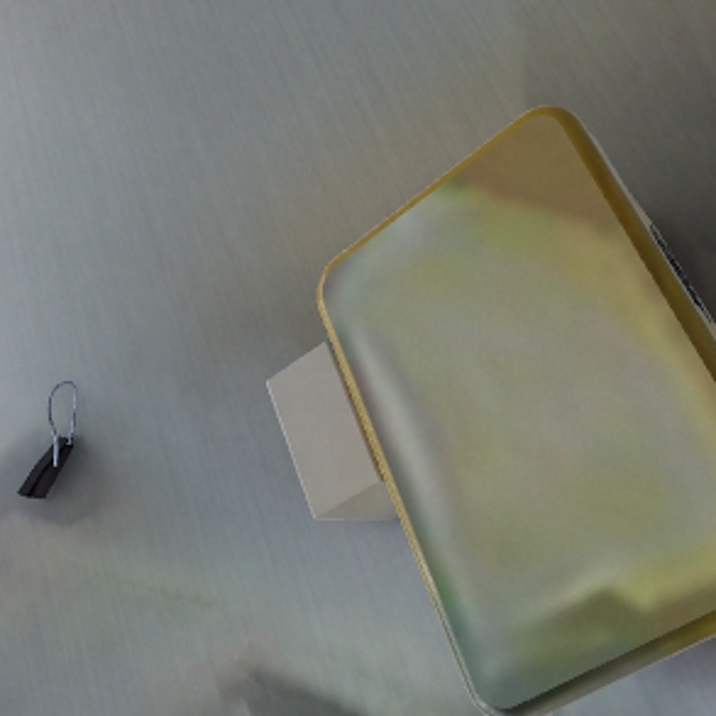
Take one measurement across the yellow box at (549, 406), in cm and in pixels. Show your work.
Physical size ≈ 21.1 cm
Edge pixels: (436, 181), (673, 654)
Size in the image = √((673 - 436)² + (654 - 181)²) = 529 px
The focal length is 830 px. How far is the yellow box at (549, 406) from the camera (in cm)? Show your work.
Depth = focal length · physical size / size in the image = 830 · 21.1 / 529 = 33.1 cm
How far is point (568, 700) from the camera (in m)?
0.304
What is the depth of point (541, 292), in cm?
33.7
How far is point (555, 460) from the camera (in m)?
0.320
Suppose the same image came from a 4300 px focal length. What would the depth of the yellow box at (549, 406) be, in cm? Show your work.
Depth = focal length · physical size / size in the image = 4300 · 21.1 / 529 = 171.5 cm
